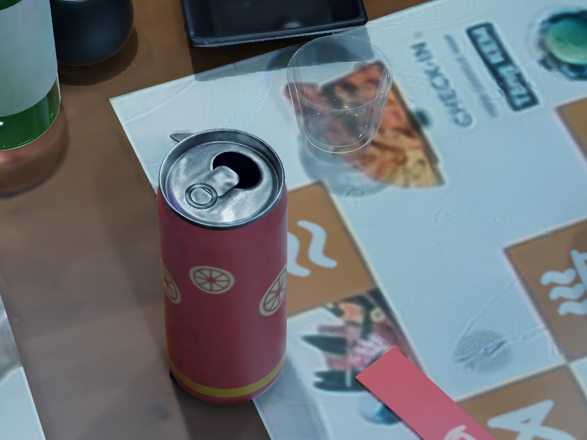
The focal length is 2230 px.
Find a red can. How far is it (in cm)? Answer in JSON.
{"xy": [207, 220], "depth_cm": 95.2}
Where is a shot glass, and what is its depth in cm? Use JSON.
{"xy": [338, 124], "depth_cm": 111.5}
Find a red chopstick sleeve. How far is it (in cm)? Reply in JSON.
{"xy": [397, 376], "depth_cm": 107.4}
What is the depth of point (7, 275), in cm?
110.4
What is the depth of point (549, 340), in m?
1.09
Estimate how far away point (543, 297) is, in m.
1.11
